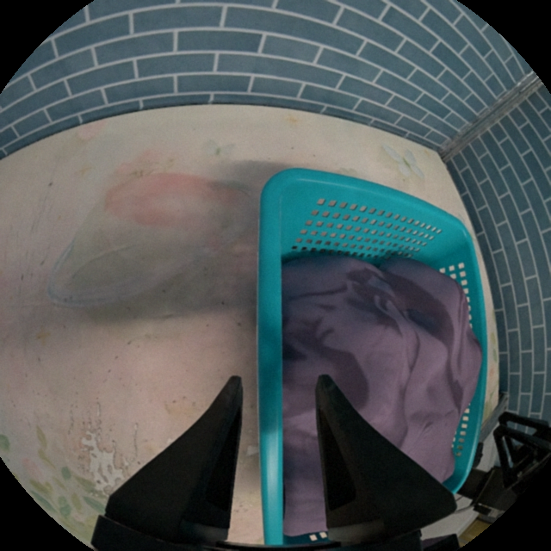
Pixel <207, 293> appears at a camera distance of 217 millimeters.
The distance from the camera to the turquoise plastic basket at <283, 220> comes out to 183 millimeters.
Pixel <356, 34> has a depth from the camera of 188 millimeters.
